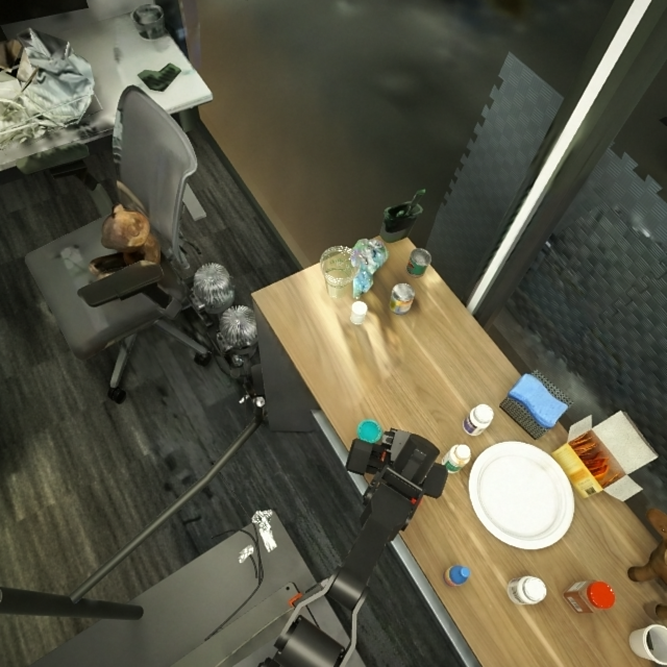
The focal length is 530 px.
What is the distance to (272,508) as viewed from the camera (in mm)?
2097

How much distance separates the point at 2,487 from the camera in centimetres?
206.9

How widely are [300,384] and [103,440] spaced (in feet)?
3.118

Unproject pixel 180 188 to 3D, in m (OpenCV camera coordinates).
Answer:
(-0.466, -0.444, 1.615)

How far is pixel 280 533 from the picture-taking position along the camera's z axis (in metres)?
1.197

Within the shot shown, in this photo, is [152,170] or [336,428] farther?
[152,170]

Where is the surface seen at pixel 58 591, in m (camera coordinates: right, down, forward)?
(-0.992, 0.932, 1.910)

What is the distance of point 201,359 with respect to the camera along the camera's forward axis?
7.621 feet

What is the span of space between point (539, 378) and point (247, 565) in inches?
30.22

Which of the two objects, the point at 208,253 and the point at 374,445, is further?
the point at 208,253

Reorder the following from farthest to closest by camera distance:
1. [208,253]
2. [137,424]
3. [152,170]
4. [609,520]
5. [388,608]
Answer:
[208,253] > [137,424] > [388,608] > [152,170] > [609,520]

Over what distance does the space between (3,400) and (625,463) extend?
7.553 feet

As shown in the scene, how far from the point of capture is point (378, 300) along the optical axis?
4.361 ft

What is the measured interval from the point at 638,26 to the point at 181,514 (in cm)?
202.1

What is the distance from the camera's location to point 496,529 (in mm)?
1060

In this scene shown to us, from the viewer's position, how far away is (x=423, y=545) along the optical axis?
1.057m

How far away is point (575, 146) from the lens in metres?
0.867
